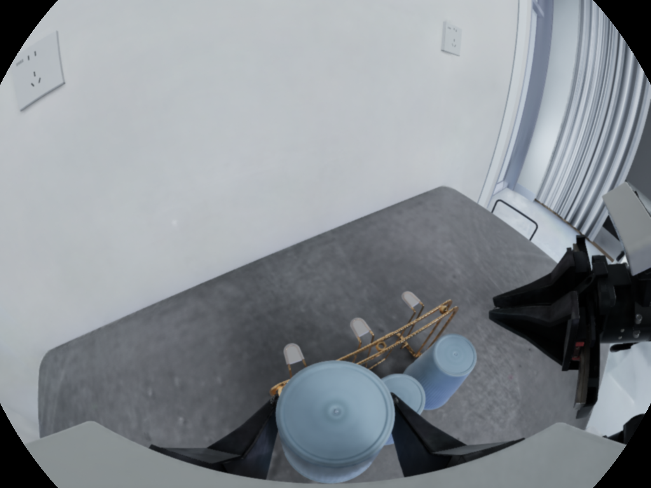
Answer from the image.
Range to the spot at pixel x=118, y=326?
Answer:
39.4 centimetres
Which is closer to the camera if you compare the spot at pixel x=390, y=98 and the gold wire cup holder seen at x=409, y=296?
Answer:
The gold wire cup holder seen at x=409, y=296
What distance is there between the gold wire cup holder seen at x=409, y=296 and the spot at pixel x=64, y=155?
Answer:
54.3 centimetres
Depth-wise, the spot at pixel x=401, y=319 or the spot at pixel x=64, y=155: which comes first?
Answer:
The spot at pixel x=64, y=155
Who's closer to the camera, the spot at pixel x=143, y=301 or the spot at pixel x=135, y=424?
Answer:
The spot at pixel x=135, y=424
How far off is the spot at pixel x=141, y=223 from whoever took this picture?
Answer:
34.9 centimetres
